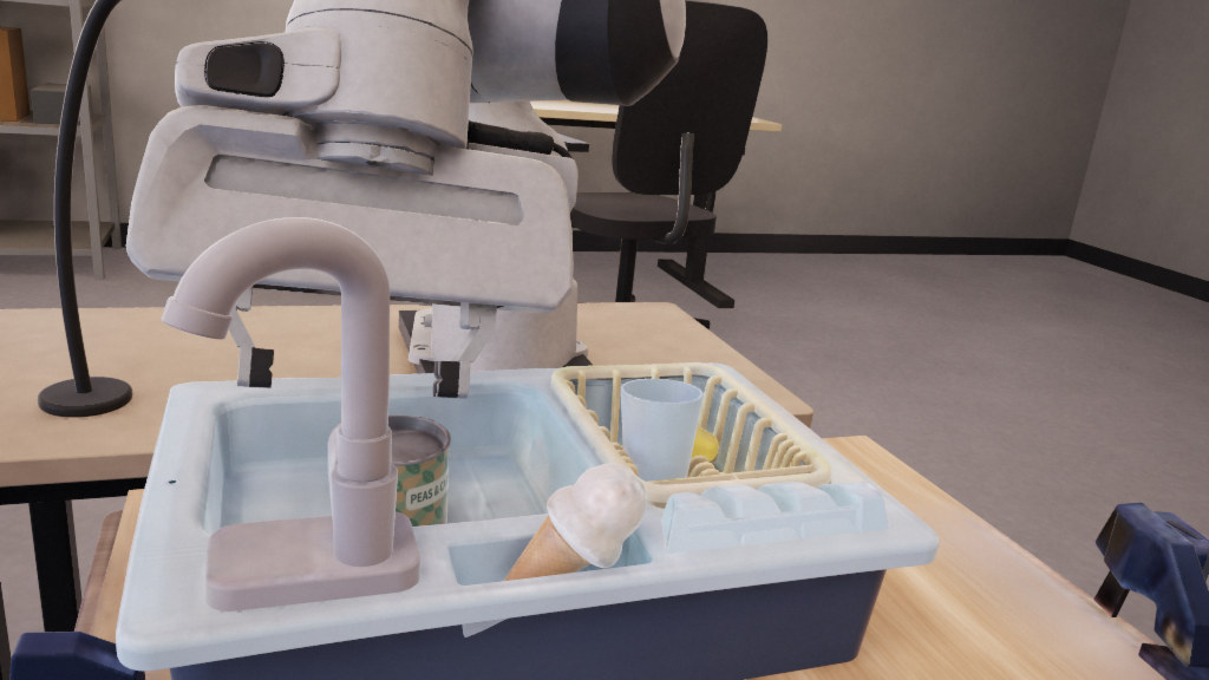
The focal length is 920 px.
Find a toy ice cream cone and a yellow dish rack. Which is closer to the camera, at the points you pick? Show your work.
Toy ice cream cone: pixel (555, 549), depth ≈ 42.4 cm
Yellow dish rack: pixel (561, 383), depth ≈ 61.7 cm
Depths: 42.4 < 61.7
Answer: toy ice cream cone
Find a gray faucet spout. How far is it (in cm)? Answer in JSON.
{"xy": [367, 409], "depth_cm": 37.1}
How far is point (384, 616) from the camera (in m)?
0.382
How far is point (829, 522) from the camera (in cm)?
47.5
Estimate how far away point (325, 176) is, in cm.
41.9
